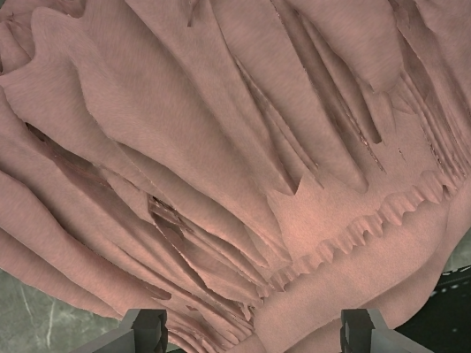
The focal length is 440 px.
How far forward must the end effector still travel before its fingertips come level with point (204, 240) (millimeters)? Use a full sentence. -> The approach depth from the fingertips to point (204, 240) is about 76 millimeters.
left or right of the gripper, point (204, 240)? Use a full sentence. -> To bring the tool in line with point (204, 240), nudge it left.
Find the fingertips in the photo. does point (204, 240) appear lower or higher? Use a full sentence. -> In the photo, point (204, 240) appears higher than the fingertips.
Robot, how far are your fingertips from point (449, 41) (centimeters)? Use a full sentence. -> Measured at the fingertips, my distance to point (449, 41) is 15.8 centimeters.
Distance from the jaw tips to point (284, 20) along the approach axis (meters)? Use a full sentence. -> The approach-axis offset between the TCP and point (284, 20) is 0.068 meters.
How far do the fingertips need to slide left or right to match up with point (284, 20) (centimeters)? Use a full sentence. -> To line the gripper up with point (284, 20), it needs to move 1.4 centimeters right.
